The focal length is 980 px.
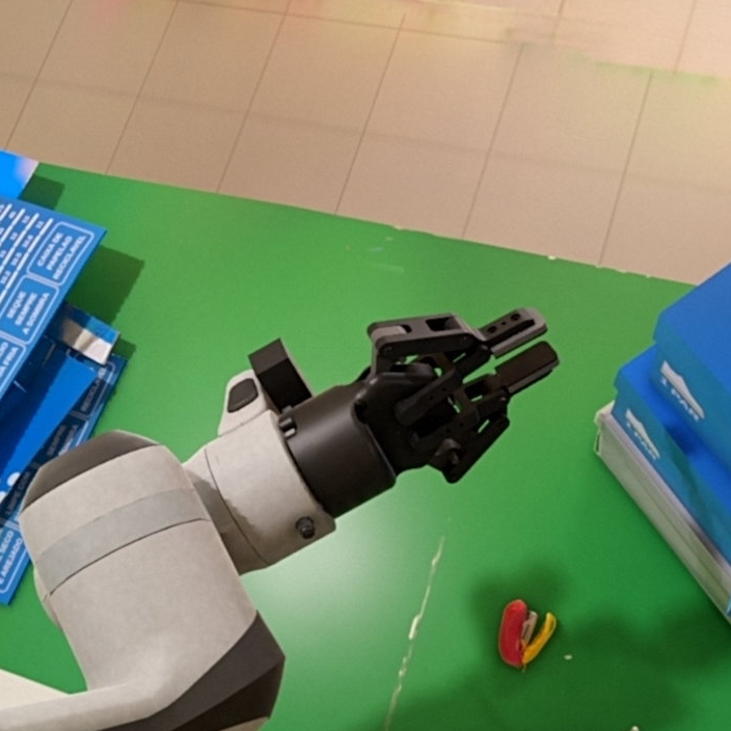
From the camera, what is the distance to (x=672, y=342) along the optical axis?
2.094 ft

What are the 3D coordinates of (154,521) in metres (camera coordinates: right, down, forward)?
(-0.109, 0.081, 0.496)

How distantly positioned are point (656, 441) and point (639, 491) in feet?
0.448

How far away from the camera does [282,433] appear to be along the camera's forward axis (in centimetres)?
60.3

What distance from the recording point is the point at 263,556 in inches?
23.18

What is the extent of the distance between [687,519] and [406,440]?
1.047ft

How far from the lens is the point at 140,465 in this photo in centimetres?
50.9

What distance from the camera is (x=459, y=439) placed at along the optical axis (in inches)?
25.48

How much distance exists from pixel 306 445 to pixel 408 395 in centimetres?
7.0

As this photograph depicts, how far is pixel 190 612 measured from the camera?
0.481m

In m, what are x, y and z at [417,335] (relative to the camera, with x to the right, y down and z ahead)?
(0.030, -0.017, 0.577)

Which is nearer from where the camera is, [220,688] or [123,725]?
[123,725]

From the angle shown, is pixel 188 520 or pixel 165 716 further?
pixel 188 520

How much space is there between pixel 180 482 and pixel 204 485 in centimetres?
5.8

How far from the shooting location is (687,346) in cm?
61.9

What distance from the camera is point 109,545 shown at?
485 millimetres
